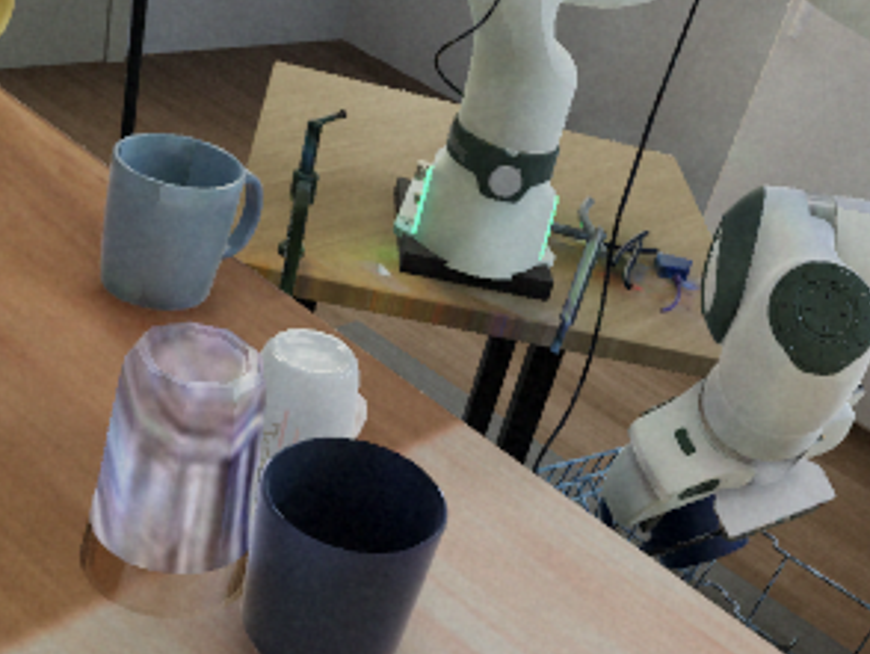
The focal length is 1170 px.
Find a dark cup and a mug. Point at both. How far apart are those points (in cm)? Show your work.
Dark cup: pixel (321, 563), depth ~ 50.3 cm
Mug: pixel (170, 232), depth ~ 75.1 cm
Difference in the image plane ~ 23.5 cm
Depth difference = 75.1 - 50.3 = 24.8 cm
Total distance = sqrt(difference in the image plane**2 + depth difference**2) = sqrt(23.5**2 + 24.8**2) = 34.2 cm
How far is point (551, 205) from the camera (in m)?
1.282
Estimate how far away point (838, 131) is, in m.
2.673
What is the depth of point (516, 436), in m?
1.636
